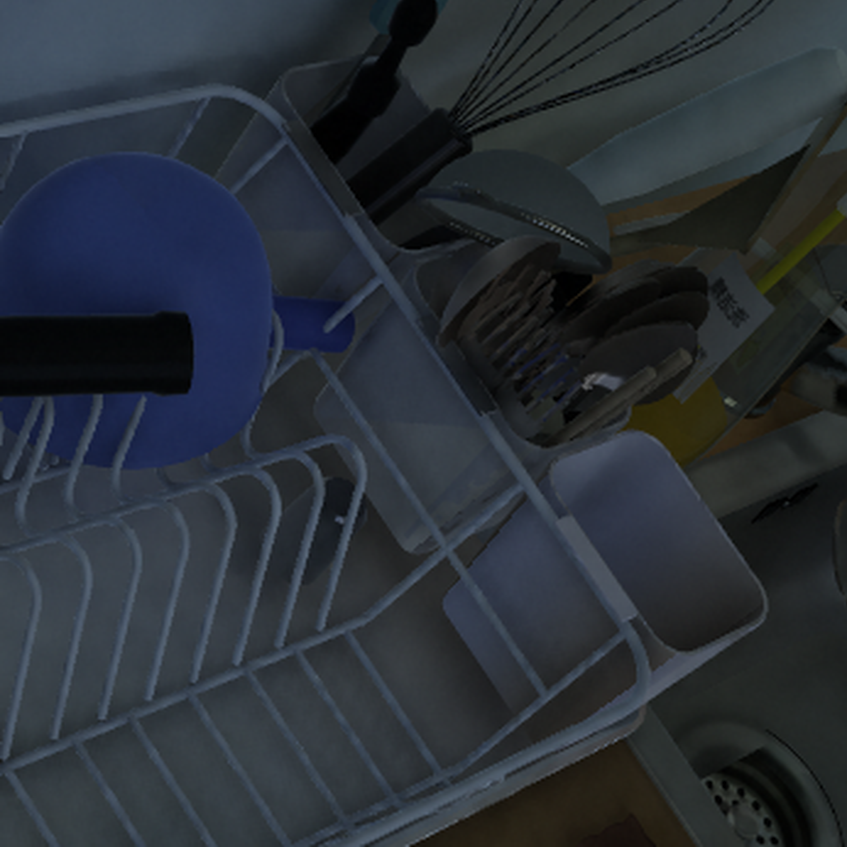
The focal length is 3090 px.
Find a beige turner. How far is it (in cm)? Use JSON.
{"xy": [745, 214], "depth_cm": 125.4}
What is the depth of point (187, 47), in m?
1.242
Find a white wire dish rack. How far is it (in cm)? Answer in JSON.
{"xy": [400, 297], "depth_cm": 125.1}
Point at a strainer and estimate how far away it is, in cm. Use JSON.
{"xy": [525, 199], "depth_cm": 118.4}
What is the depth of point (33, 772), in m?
1.139
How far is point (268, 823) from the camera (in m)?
1.194
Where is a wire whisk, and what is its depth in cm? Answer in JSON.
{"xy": [427, 145], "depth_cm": 130.6}
